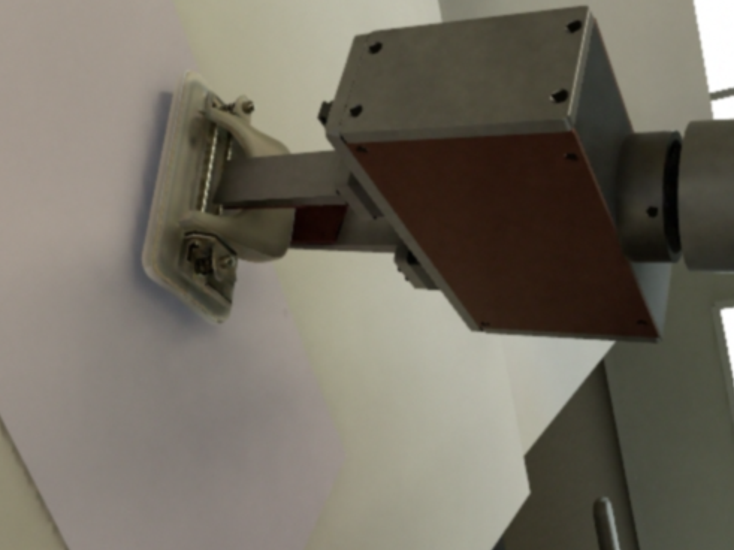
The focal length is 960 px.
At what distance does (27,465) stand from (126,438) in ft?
0.180

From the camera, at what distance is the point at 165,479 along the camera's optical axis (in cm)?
38.3

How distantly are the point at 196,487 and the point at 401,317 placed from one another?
30.2 cm

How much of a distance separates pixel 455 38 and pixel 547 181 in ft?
0.182

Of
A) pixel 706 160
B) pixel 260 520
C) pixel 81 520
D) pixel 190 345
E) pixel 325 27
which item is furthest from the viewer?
pixel 325 27

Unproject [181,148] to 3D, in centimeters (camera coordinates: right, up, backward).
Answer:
(-7.9, 5.4, -40.3)

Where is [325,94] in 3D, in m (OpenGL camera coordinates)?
(-0.027, 0.116, -0.619)

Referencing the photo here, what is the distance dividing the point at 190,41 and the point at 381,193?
17.6 cm

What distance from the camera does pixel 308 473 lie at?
0.500 metres

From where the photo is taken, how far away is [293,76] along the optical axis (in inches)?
22.69

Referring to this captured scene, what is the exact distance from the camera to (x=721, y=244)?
0.313 metres

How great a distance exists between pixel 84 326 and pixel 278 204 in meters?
0.093

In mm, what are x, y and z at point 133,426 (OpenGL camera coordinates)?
(-90, -59, -369)

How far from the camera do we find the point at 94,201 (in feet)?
1.212

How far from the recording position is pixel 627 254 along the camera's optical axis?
33.6cm

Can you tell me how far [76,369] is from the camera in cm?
34.3

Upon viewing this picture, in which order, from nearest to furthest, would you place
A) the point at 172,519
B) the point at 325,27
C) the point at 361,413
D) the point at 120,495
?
the point at 120,495, the point at 172,519, the point at 361,413, the point at 325,27

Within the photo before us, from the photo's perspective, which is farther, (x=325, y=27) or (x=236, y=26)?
(x=325, y=27)

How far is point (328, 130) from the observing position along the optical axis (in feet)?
1.038

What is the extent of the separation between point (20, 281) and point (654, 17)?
719 mm

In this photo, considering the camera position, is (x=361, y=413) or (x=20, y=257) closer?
(x=20, y=257)

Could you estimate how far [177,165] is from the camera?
0.398 metres
